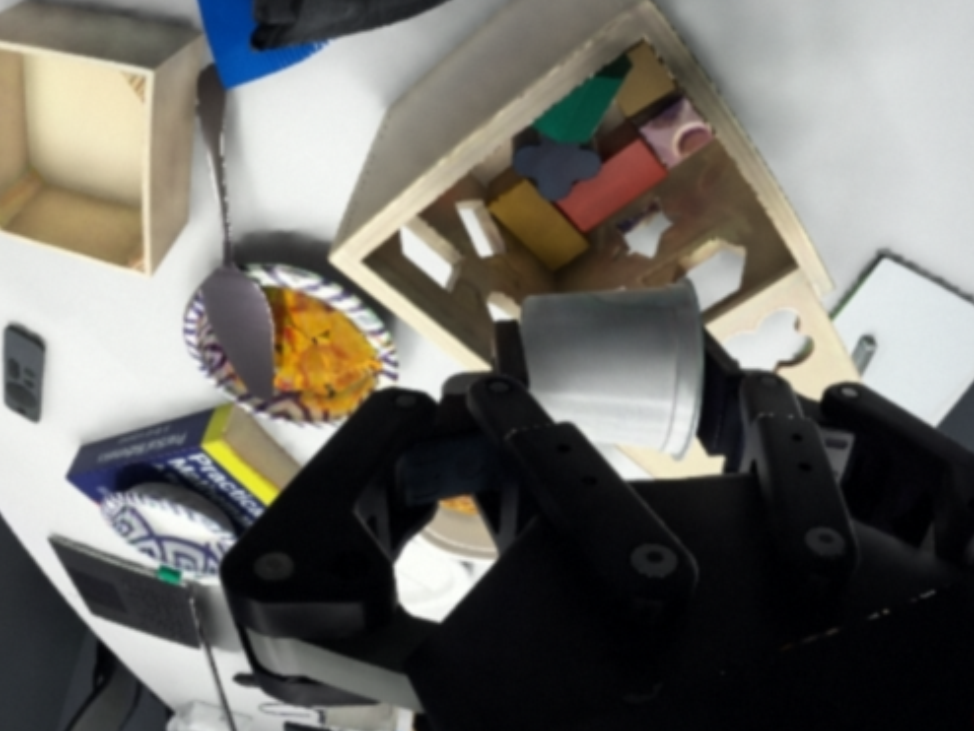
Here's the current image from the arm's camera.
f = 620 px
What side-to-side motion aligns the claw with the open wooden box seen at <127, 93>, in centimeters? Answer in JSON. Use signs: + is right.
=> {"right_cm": -23.6}
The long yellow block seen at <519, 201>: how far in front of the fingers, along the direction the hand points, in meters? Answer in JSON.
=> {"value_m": 0.164}
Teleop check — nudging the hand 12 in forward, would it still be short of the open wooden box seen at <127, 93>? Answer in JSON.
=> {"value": false}
